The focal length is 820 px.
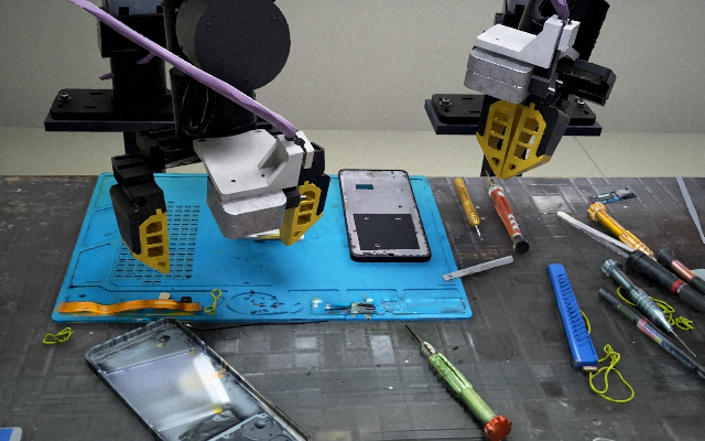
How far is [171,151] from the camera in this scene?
1.780 ft

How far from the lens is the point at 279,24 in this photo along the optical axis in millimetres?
471

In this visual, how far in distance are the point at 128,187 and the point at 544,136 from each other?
29.5cm

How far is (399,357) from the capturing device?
0.628 metres

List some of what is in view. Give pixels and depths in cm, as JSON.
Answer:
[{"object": "green screwdriver", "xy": [499, 425], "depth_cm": 54.9}, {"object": "long silver tweezers", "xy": [599, 237], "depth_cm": 79.2}, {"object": "gray metal screwdriver", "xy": [638, 294], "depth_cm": 69.6}, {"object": "slender gold screwdriver", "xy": [475, 223], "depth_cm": 78.8}]

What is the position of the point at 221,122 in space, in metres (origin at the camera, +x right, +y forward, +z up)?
(-0.088, 0.552, 0.066)

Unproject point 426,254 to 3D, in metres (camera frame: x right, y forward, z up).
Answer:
(0.067, 0.736, -0.030)

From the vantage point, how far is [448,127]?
99.3cm

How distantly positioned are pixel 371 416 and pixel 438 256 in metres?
0.212

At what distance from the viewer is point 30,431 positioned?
21.37 inches

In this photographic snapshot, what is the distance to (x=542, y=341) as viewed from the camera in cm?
65.6

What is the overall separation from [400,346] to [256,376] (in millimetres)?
116

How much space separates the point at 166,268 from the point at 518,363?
27.6 centimetres

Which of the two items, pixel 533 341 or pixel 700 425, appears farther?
pixel 533 341

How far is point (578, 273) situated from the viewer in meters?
0.740

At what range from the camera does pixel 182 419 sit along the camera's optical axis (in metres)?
0.556
